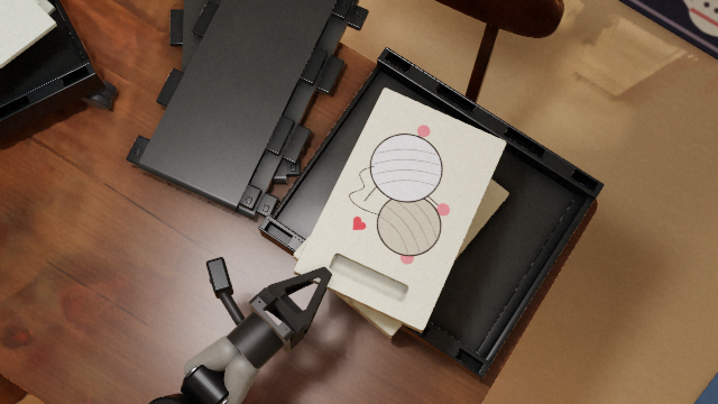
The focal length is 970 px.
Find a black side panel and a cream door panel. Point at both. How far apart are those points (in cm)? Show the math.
Black side panel: at (191, 152), depth ≈ 139.5 cm
Cream door panel: at (421, 163), depth ≈ 124.9 cm
Difference across the image ≈ 32.1 cm
Depth difference = 139.5 − 124.9 = 14.6 cm
Distance = √(difference across the image² + depth difference²) = √(32.1² + 14.6²) = 35.3 cm
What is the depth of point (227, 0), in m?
1.45
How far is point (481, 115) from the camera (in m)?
1.40
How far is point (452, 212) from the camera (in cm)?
123.1
